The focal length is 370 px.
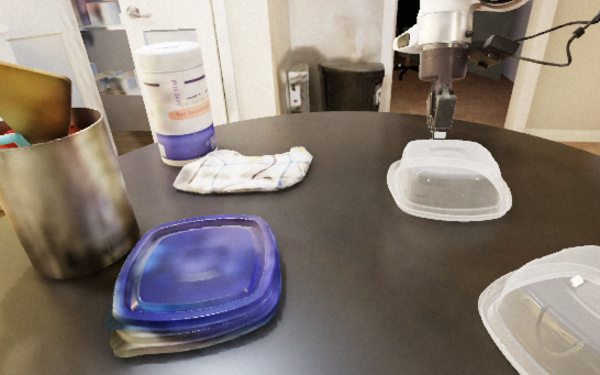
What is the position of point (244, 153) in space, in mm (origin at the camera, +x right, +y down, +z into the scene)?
(-110, -68, 736)

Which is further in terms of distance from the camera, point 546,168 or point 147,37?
point 147,37

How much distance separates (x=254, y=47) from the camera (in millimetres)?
1955

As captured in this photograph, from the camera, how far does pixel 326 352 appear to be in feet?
1.145

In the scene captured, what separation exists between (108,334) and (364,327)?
256mm

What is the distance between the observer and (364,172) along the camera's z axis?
0.644 meters

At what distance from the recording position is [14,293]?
0.439 meters

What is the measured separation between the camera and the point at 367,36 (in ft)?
7.777

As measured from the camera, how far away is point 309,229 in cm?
51.2

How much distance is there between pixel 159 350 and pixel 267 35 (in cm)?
182.0

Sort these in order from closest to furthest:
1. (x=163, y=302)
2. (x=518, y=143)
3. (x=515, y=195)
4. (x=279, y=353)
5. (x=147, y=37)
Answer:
(x=279, y=353) → (x=163, y=302) → (x=515, y=195) → (x=518, y=143) → (x=147, y=37)

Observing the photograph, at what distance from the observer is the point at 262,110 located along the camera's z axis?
2.130 m

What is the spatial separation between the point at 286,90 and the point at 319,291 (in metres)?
2.093

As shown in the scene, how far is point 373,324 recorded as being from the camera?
1.221 feet

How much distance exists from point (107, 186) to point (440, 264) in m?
0.404

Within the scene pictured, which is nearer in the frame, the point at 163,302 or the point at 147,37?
the point at 163,302

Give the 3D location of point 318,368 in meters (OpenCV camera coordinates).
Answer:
(0.016, 0.161, 0.336)
